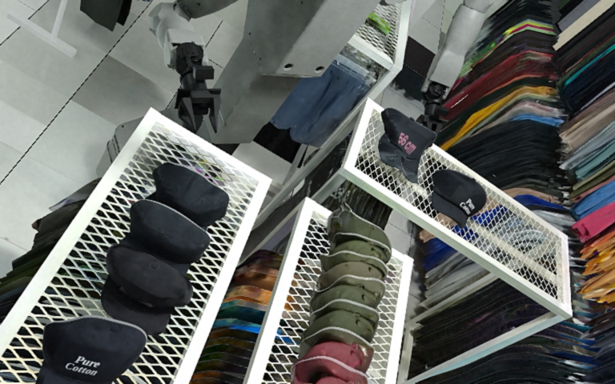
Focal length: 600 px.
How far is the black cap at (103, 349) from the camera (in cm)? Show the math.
Physical size ≈ 19.0 cm
Opposite edges: (42, 349), (143, 349)
Apparent size = 143 − 42 = 101 px
Depth = focal length × physical size / apparent size = 600 × 19.0 / 101 = 112.9 cm
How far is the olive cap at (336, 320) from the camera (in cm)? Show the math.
Physical size ≈ 17.5 cm
Opposite edges: (310, 320), (378, 321)
Apparent size = √((378 − 310)² + (321 − 320)²) = 68 px
Depth = focal length × physical size / apparent size = 600 × 17.5 / 68 = 154.4 cm
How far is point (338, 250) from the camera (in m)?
1.657
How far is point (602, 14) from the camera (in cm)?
313.7
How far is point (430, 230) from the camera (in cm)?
202.9
